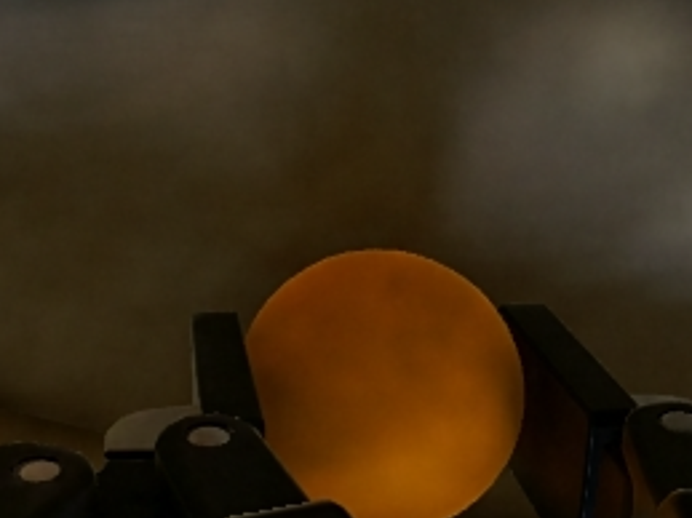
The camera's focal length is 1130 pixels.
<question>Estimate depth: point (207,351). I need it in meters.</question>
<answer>Roughly 0.151 m.</answer>
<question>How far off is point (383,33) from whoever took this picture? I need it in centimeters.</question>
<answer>17.9 cm, roughly.</answer>
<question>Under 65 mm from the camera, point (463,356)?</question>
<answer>Nope.</answer>
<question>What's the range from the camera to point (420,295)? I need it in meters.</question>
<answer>Its depth is about 0.150 m.</answer>
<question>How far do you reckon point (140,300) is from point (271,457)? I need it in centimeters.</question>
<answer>Around 8.8 cm.</answer>
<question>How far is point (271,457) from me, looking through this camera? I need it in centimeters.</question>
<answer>Somewhere near 11.8 cm.</answer>
